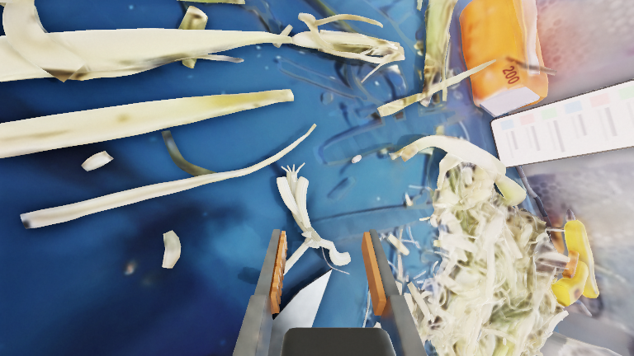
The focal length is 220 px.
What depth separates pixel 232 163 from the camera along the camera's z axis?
179 mm

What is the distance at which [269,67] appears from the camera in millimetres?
205

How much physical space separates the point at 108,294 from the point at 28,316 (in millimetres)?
34

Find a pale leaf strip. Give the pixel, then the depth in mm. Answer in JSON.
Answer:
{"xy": [187, 109], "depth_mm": 160}

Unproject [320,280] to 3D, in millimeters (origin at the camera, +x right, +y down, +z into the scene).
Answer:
(3, 89, 189)

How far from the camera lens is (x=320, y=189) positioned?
8.23 inches

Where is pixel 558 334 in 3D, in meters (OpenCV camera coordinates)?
(0.315, 0.204, 0.286)

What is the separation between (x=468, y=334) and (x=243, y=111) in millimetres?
320

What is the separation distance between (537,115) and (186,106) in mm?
436

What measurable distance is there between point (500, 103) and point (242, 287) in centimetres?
36.9

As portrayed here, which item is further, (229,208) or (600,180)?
(600,180)

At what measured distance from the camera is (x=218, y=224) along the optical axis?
168 millimetres

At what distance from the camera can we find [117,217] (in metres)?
0.144

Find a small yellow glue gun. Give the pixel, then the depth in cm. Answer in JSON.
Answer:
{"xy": [579, 242], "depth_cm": 30.1}

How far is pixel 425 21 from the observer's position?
31.0 cm

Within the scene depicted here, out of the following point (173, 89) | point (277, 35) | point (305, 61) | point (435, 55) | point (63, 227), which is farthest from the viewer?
point (435, 55)

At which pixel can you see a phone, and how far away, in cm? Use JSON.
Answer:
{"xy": [578, 116], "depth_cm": 28.6}

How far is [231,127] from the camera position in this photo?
18.3 cm

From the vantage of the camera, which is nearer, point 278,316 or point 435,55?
point 278,316

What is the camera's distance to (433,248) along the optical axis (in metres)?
0.260
